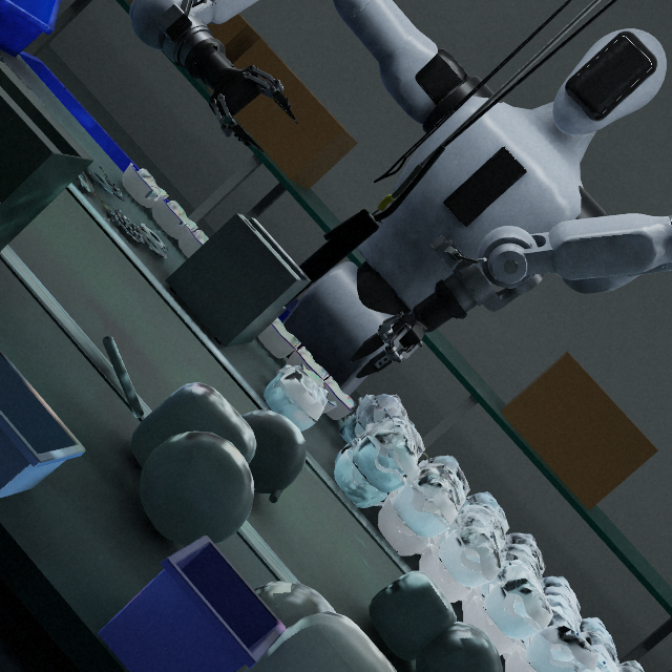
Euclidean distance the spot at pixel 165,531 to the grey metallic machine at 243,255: 3 feet.
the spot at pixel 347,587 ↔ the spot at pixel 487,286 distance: 2 feet.
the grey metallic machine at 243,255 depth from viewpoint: 6 feet.
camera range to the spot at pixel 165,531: 4 feet.
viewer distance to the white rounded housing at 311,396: 6 feet.
